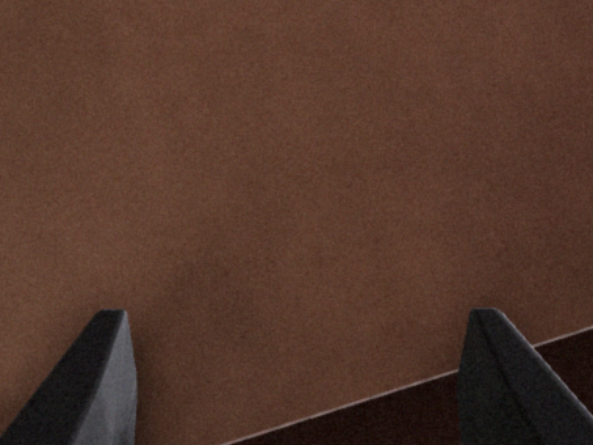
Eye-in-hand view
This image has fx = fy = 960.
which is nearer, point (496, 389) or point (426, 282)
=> point (496, 389)
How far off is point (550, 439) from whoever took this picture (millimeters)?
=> around 83 mm
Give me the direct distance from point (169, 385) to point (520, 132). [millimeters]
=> around 62 mm
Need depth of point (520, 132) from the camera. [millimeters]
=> around 140 mm
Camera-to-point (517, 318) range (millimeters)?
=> around 129 mm
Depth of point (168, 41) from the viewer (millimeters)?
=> around 136 mm
